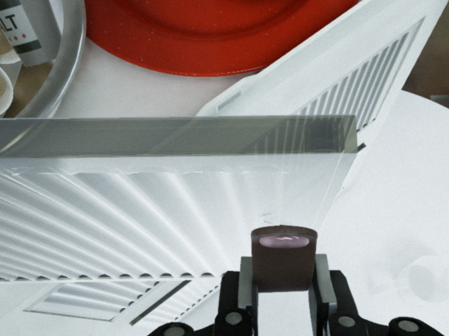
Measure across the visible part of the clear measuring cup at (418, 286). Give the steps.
Real size ≈ 7.7 cm
Opposite edges: (406, 266), (430, 304)
Size in pixels = √((430 - 406)² + (304 - 266)²) = 45 px
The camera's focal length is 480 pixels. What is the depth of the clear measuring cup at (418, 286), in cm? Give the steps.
Depth = focal length · real size / size in pixels = 480 · 7.7 / 45 = 82.1 cm
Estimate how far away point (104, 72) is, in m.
0.360
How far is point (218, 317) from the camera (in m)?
0.149
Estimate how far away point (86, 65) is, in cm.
36.2
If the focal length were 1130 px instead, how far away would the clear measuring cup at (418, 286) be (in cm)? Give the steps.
Depth = focal length · real size / size in pixels = 1130 · 7.7 / 45 = 193.4 cm
